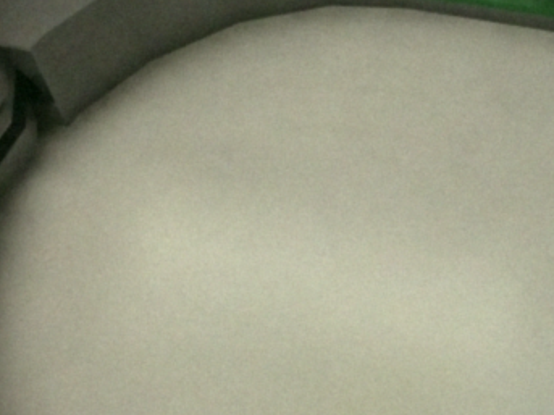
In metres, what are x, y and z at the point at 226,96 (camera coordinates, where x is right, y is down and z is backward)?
(-0.007, -0.016, -0.140)

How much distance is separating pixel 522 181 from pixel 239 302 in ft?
0.131

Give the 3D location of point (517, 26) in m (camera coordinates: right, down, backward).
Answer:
(0.037, -0.027, -0.139)

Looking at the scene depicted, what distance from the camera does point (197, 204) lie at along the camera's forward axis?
129mm

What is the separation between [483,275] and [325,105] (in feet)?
0.117

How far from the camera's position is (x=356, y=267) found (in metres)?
0.119

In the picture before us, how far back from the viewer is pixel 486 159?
0.126 meters

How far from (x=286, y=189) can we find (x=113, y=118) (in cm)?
3.0

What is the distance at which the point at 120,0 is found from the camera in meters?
0.135

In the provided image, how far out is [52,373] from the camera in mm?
118

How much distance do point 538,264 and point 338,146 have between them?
3.3cm

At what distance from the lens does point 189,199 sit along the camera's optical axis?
12.9 cm

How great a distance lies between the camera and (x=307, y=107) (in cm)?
13.6

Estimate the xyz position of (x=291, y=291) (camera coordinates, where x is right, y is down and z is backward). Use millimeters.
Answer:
(2, 10, -119)

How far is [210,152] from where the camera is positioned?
0.439 ft

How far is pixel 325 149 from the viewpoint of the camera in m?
0.131
